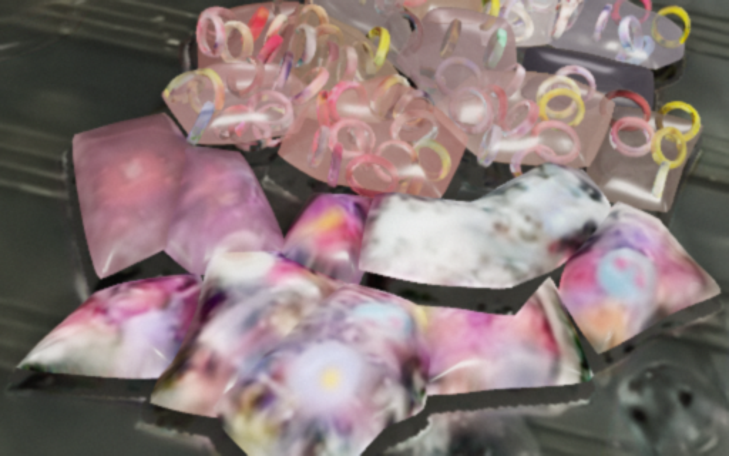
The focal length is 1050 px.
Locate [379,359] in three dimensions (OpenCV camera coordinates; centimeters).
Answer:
(0.5, 4.8, 38.5)

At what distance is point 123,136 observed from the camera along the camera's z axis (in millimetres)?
431

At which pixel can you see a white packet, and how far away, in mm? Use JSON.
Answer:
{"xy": [533, 241], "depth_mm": 423}

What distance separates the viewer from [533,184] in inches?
17.22

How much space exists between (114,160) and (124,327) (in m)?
0.075

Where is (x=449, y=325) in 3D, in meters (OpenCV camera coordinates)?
(0.032, 0.037, 0.400)

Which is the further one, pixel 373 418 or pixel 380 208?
pixel 380 208

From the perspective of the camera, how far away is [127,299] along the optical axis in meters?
0.390

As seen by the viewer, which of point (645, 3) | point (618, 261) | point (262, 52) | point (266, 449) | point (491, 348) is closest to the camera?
point (266, 449)

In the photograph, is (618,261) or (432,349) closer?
(432,349)

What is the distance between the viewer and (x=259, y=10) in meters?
0.467

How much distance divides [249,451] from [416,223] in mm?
111

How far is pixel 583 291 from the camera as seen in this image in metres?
0.420

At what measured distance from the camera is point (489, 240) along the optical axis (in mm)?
419

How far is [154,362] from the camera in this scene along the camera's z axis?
38.4 centimetres

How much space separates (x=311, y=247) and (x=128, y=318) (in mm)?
75

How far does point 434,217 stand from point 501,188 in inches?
1.39

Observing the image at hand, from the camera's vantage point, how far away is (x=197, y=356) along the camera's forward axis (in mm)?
381
